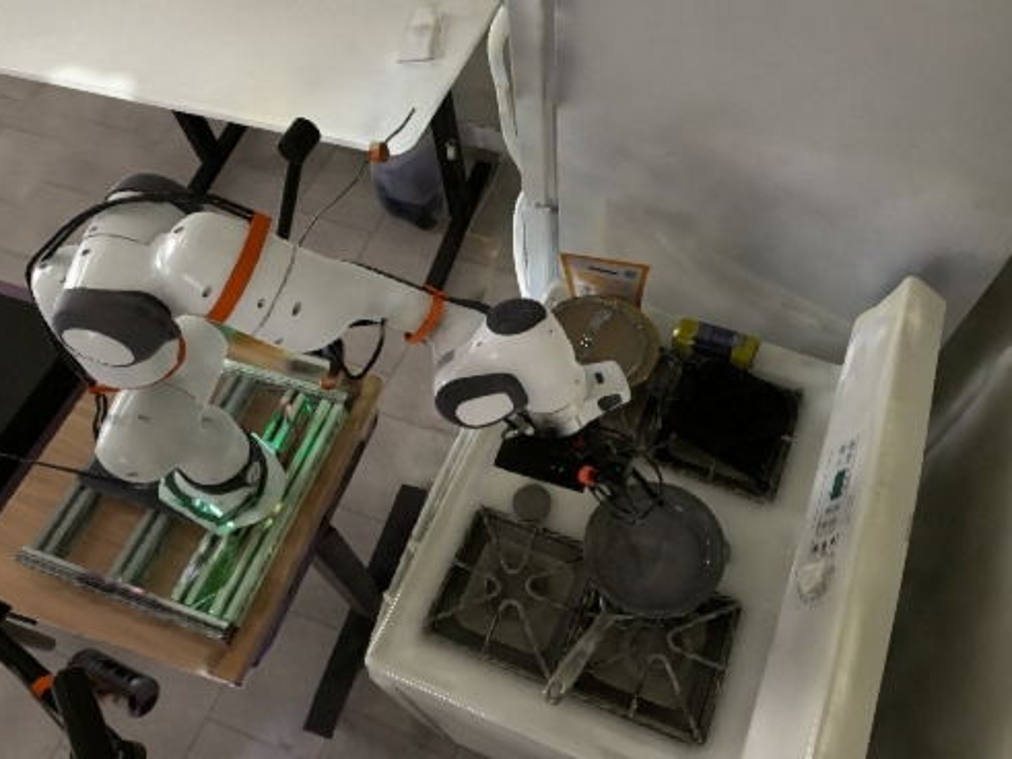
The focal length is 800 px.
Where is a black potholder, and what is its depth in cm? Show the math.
Position in the image: (730, 407)
Edge pixels: (688, 384), (776, 443)
Apparent size = √((776 - 688)² + (443 - 384)²) = 106 px
True size ≈ 17.2 cm
Distance from the camera = focal length × true size / apparent size = 800 × 17.2 / 106 = 129.8 cm
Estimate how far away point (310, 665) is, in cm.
206.2
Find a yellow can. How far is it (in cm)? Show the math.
Position in the image: (738, 353)
Edge pixels: (674, 331), (756, 354)
Apparent size = √((756 - 674)² + (354 - 331)²) = 85 px
True size ≈ 14.2 cm
Distance from the camera = focal length × true size / apparent size = 800 × 14.2 / 85 = 133.6 cm
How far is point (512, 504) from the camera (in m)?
1.28
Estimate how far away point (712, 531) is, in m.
1.19
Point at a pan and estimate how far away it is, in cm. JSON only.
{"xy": [683, 551], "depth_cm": 120.4}
